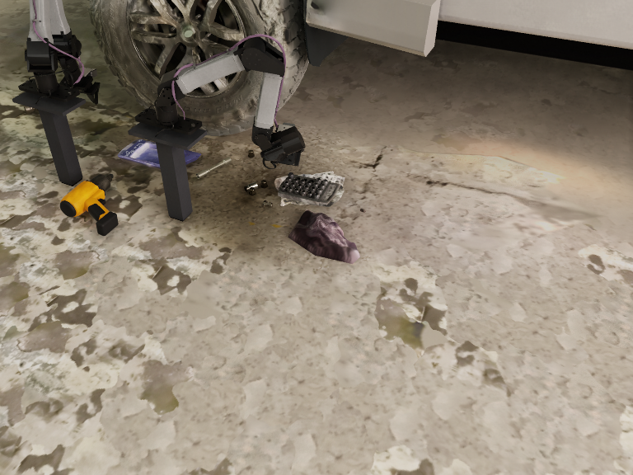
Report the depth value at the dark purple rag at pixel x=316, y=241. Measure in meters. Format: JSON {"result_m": 1.91}
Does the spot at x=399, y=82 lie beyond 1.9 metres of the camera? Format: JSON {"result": true}
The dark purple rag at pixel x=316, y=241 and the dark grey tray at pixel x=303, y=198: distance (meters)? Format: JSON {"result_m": 0.23}
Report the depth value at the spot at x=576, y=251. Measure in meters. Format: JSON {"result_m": 1.92}
